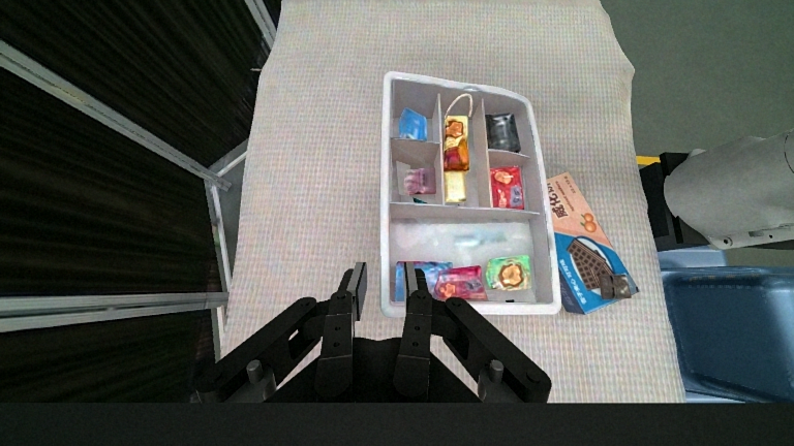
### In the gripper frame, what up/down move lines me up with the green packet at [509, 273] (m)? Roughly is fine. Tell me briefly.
Move 0.03 m down.

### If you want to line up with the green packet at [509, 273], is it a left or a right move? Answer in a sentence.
For alignment with the green packet at [509, 273], the direction of travel is right.

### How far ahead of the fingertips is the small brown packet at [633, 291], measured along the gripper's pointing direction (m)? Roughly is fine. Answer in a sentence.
Counting only the direction the gripper points, the small brown packet at [633, 291] is ahead of the jaw tips by 0.17 m.

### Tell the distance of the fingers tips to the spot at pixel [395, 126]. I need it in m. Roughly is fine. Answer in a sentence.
From the end effector fingertips to the spot at pixel [395, 126] it is 0.18 m.

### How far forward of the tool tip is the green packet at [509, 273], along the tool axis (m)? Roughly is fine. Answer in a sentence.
The axial distance from the jaws to the green packet at [509, 273] is 0.05 m.

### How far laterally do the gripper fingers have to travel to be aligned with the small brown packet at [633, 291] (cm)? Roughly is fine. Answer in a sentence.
The lateral move that lines the hand up with the small brown packet at [633, 291] is 36 cm right.

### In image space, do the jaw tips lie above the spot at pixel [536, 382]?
Yes.

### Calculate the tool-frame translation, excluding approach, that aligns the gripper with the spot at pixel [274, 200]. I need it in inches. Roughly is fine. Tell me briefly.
Go 8 in left and 1 in down.

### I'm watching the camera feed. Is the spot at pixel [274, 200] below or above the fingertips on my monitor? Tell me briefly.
The spot at pixel [274, 200] appears above the fingertips in the photo.

